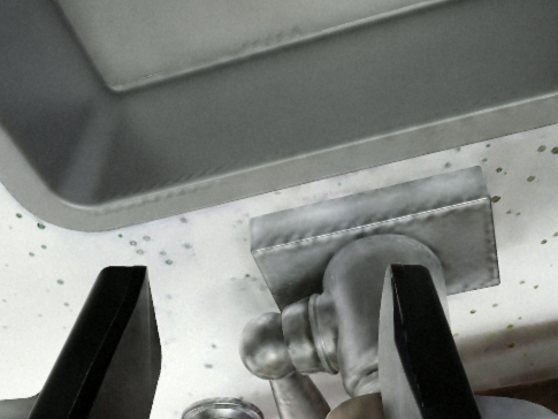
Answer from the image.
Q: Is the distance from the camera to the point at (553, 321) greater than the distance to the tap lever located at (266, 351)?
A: yes
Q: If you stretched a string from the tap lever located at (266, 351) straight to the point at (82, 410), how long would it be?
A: approx. 15.6 centimetres
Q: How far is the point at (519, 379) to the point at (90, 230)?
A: approx. 23.3 centimetres
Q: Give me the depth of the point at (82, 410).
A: approx. 7.1 centimetres
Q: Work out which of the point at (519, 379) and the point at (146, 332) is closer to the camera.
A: the point at (146, 332)
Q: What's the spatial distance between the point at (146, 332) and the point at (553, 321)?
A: approx. 25.3 centimetres
